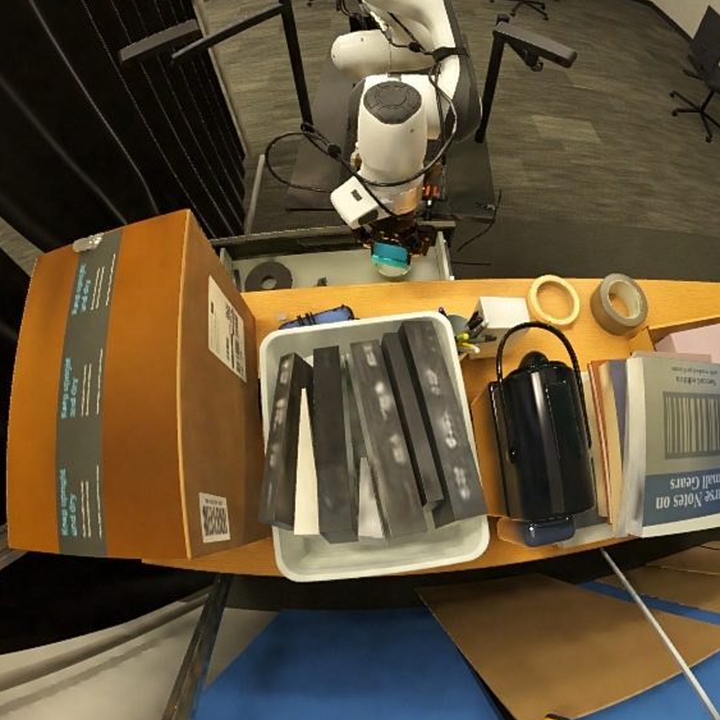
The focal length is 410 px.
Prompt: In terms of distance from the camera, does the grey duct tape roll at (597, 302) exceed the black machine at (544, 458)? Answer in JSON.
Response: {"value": true}

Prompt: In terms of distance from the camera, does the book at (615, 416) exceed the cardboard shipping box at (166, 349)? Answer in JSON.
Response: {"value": true}

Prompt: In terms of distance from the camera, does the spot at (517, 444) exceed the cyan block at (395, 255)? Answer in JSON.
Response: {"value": false}

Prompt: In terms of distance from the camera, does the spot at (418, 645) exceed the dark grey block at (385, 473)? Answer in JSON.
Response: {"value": true}

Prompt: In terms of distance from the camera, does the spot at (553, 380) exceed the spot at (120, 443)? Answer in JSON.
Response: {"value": true}

